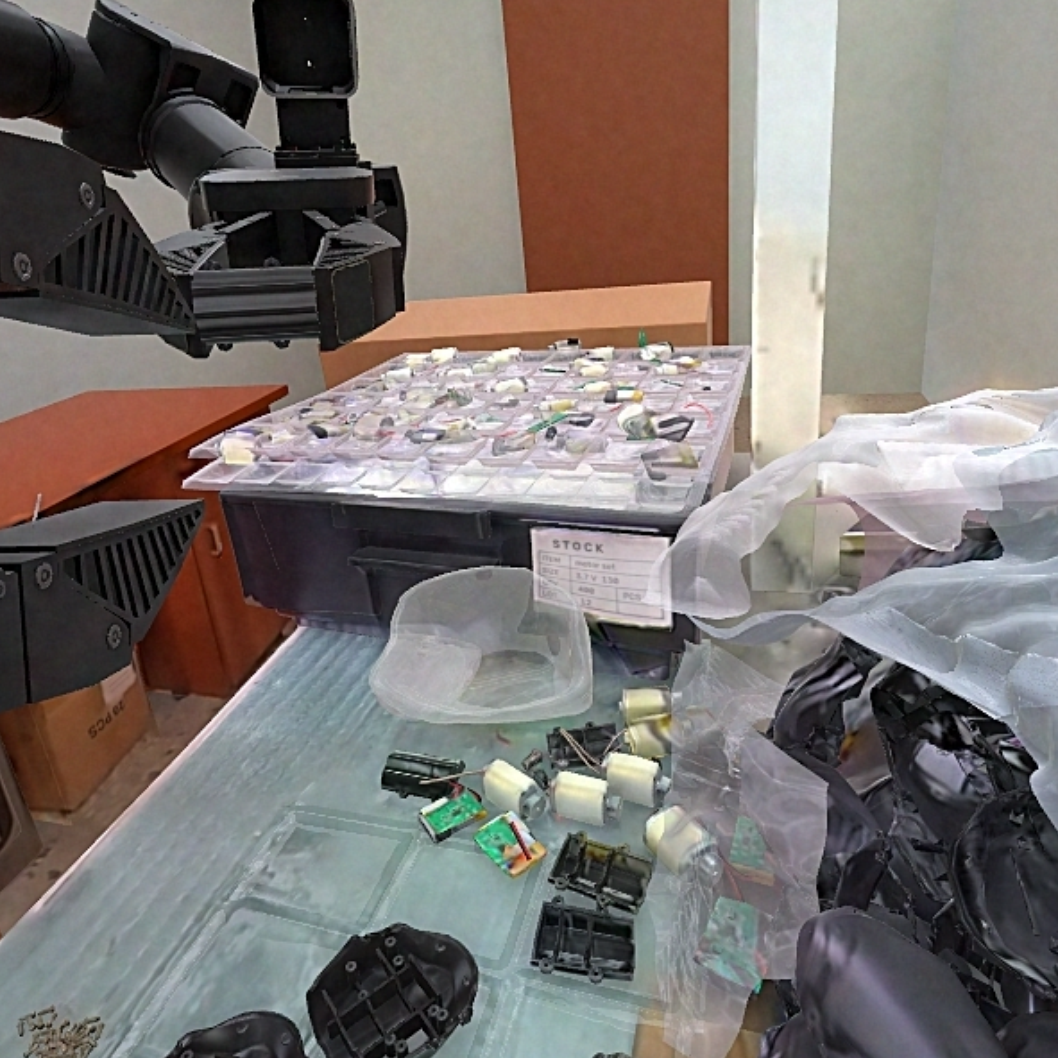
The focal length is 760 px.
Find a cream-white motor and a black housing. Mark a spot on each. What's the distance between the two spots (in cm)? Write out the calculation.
Cream-white motor: at (639, 774), depth: about 36.3 cm
Black housing: at (858, 989), depth: about 22.1 cm
Difference in the image plane: about 3.5 cm
Depth difference = 36.3 - 22.1 = 14.2 cm
Distance = sqrt(difference in the image plane^2 + depth difference^2) = sqrt(3.5^2 + 14.2^2) = 14.6 cm
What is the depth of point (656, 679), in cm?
45.6
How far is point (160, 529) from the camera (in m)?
0.17
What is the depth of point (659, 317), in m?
1.44
